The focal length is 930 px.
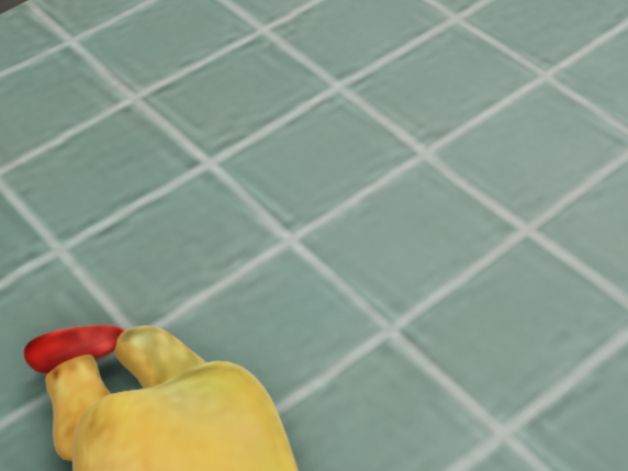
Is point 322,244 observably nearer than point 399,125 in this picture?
Yes

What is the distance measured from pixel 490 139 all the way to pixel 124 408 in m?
0.134

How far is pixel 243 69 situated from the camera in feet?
0.978

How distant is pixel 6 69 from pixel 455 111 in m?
0.146

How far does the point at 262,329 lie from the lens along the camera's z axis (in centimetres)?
23.1

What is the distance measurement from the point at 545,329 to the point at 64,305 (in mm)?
122

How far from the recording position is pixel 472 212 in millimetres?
248

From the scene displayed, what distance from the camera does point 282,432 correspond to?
187 mm

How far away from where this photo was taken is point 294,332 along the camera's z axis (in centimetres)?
23.0

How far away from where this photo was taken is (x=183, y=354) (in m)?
0.208

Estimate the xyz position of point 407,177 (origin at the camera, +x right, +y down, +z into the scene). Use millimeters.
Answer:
(26, -16, 260)

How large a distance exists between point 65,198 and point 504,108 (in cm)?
12.9

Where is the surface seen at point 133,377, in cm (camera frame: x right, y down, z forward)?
(-4.4, 3.4, 22.6)

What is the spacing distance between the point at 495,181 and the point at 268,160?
6.5 cm

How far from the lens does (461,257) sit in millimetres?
239

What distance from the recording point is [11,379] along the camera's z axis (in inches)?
9.07

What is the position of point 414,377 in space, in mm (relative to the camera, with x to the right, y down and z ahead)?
(24, 33, 217)

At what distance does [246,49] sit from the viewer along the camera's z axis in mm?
304

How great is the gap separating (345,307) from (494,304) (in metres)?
0.037
